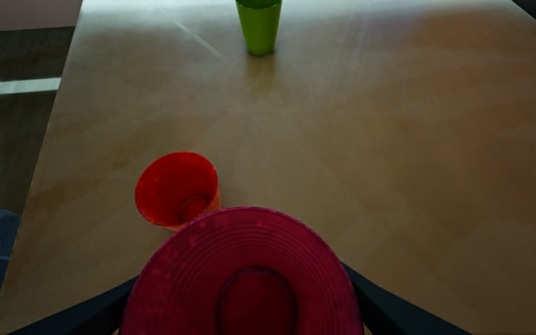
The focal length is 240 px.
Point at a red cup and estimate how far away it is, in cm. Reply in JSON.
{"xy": [163, 202], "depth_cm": 26.6}
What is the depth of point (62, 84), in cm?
41.2
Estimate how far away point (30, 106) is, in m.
1.369
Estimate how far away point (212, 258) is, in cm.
12.3
